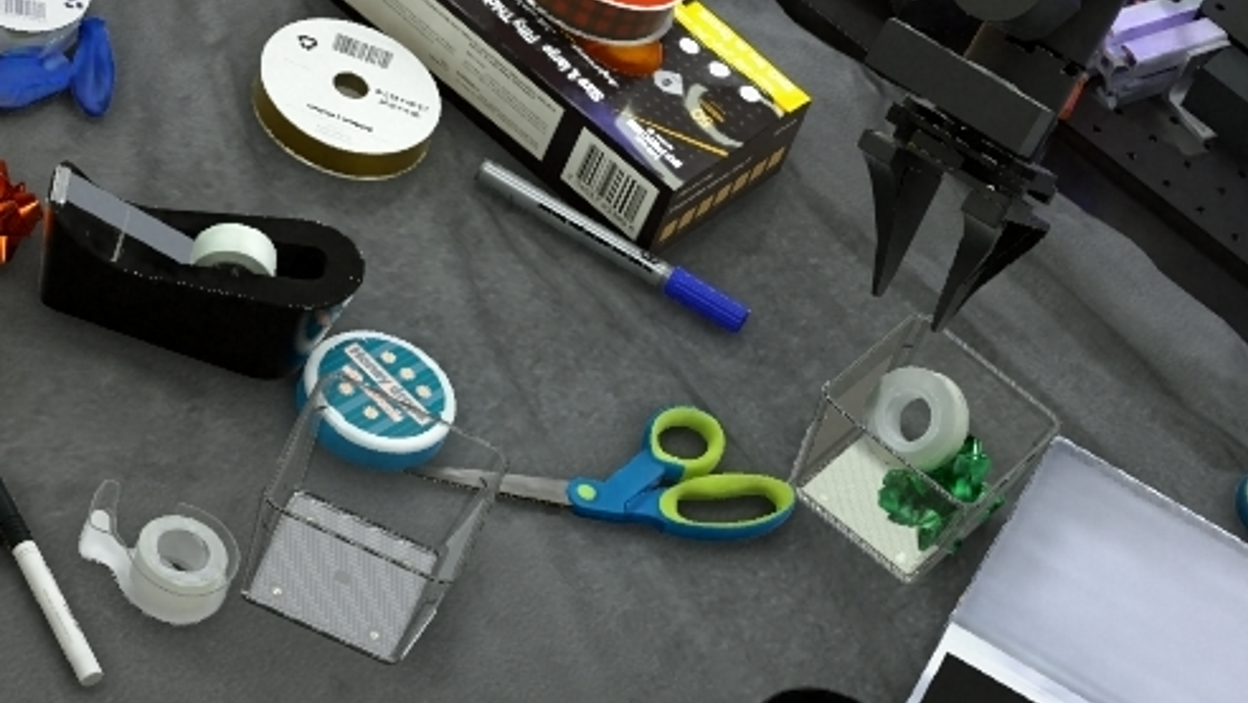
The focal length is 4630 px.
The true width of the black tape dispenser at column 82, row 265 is 7 cm.
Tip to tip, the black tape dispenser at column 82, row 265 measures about 15 cm.
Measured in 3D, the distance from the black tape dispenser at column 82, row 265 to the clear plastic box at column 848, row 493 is 41 cm.
